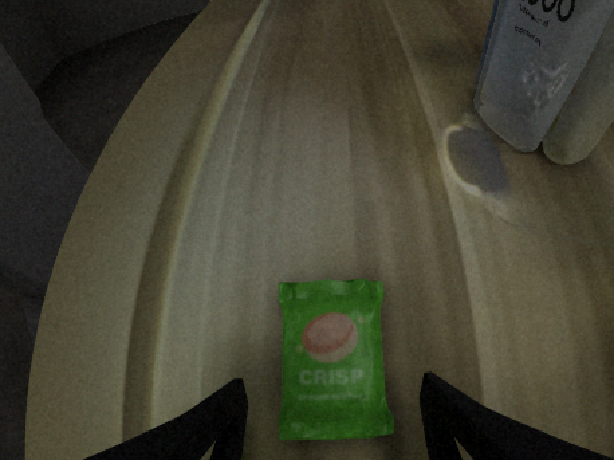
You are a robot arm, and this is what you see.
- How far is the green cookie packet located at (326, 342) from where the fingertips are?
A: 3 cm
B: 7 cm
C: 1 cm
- A
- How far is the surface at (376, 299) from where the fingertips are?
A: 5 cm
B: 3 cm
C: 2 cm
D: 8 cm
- A
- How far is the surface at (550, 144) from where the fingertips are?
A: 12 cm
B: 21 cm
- B
